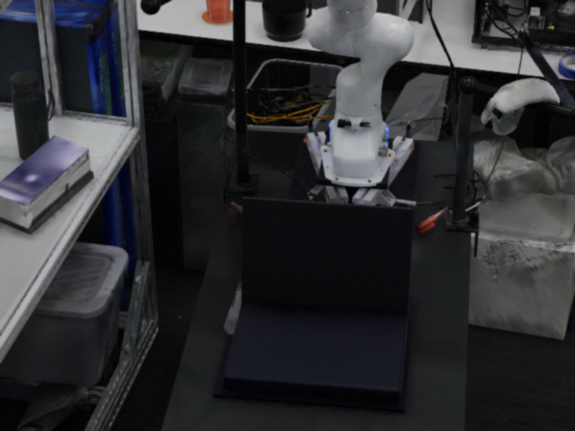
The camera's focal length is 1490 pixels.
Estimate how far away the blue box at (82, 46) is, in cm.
411.9
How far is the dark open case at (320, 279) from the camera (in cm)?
314.0
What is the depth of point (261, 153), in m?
3.824
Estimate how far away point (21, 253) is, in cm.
353.5
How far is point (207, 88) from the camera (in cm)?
437.1
